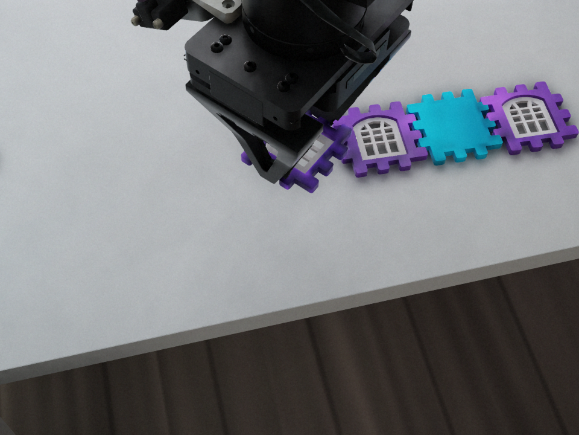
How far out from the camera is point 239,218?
0.49 meters

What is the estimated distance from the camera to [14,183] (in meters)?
0.50

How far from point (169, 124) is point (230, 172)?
5.6cm

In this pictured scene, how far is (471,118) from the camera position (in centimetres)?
52.4

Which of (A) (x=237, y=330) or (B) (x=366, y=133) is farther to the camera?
(B) (x=366, y=133)

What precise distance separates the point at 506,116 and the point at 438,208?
85mm

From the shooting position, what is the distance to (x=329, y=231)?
48.3cm

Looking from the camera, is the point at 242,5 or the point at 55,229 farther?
the point at 55,229

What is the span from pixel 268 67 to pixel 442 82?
0.718 ft

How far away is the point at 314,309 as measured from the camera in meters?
0.47

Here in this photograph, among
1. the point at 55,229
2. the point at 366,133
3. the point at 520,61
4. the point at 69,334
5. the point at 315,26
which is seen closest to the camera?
the point at 315,26

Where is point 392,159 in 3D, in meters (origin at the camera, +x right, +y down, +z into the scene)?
(0.064, -0.036, 0.505)

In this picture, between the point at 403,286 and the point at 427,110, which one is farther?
the point at 427,110

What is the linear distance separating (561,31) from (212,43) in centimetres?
31.0

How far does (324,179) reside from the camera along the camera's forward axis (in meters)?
0.50

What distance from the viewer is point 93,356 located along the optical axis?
0.45 m

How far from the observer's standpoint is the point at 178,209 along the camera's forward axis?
1.604ft

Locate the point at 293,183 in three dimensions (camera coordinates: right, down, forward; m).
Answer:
(0.002, -0.019, 0.449)

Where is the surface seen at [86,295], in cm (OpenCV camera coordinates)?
(-11.5, 4.4, 45.7)

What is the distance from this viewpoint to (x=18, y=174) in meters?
0.50

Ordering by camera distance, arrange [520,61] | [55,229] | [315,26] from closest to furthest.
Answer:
[315,26]
[55,229]
[520,61]

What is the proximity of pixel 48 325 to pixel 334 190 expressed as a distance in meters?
0.19
